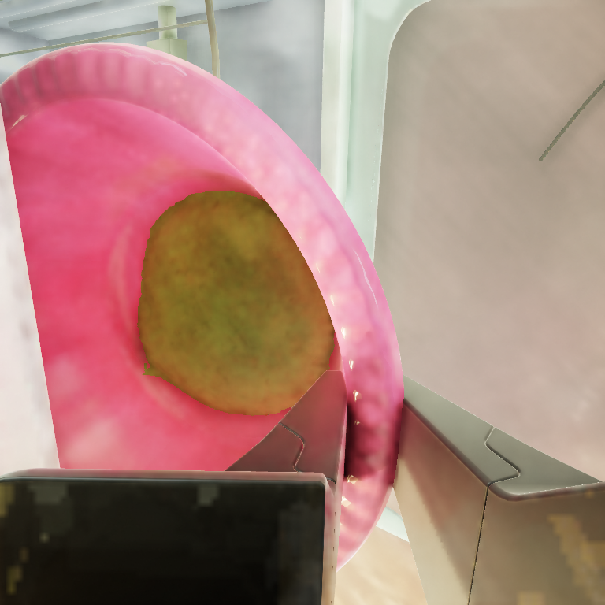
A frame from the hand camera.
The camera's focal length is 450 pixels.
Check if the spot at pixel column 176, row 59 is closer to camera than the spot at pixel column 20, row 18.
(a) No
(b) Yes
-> b
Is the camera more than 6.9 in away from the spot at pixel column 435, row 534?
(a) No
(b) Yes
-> a
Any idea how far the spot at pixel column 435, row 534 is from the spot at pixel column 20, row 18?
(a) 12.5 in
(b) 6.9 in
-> a
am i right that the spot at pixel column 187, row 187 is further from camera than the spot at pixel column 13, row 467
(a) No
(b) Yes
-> b
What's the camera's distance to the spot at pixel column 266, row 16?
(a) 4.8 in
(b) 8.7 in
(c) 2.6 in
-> b
